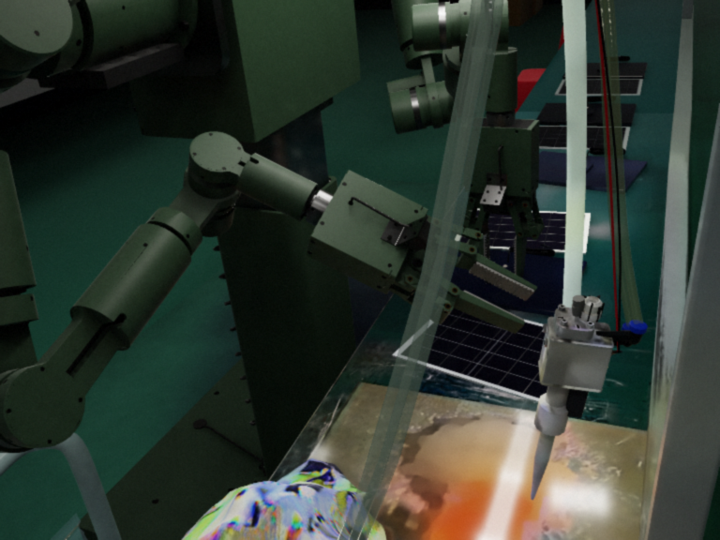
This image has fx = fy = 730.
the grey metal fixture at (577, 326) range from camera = 0.54 metres
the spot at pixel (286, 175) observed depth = 0.74 metres
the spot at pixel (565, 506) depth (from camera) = 0.68 metres
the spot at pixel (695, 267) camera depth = 0.45 metres
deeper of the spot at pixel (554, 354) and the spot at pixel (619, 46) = the spot at pixel (619, 46)
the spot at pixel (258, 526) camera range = 0.59 metres
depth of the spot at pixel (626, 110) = 1.69 metres
